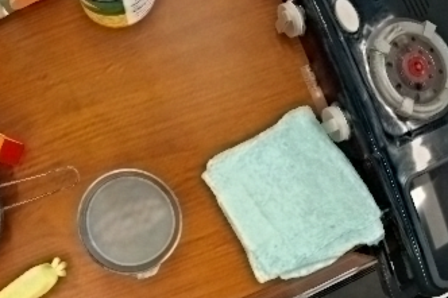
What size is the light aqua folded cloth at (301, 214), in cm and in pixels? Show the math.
Real size ≈ 12.2 cm
Edge pixels: (259, 134), (329, 265)
Size in pixels = √((329 - 259)² + (265 - 134)²) = 149 px
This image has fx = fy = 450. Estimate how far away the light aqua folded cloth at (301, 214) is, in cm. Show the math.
Depth = focal length × real size / size in pixels = 450 × 12.2 / 149 = 36.8 cm
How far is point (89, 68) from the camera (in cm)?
35.0
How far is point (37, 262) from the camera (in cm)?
33.3
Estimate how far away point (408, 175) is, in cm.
33.3
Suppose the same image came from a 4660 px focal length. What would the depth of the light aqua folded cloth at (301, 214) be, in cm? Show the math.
Depth = focal length × real size / size in pixels = 4660 × 12.2 / 149 = 381.6 cm
